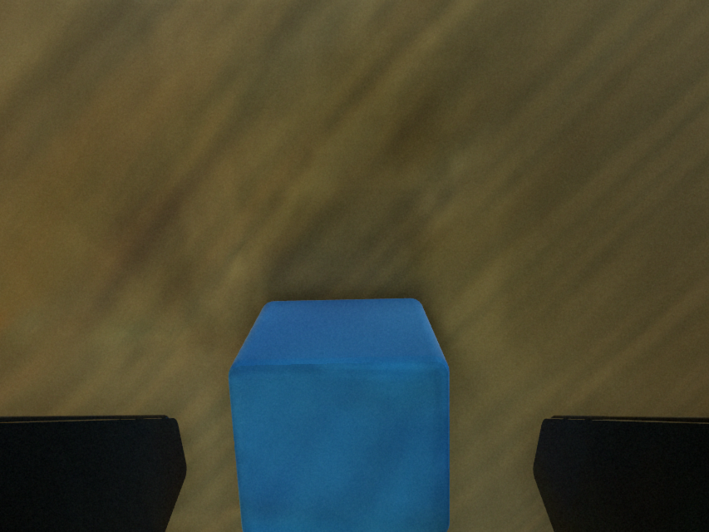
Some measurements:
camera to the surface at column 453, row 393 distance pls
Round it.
0.10m
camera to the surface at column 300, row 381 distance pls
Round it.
0.07m
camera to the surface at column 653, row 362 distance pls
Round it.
0.10m
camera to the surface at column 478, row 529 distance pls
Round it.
0.11m
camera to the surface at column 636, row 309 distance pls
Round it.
0.10m
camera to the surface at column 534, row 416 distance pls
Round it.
0.11m
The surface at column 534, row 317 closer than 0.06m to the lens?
no
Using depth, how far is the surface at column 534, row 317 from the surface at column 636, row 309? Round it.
0.02m
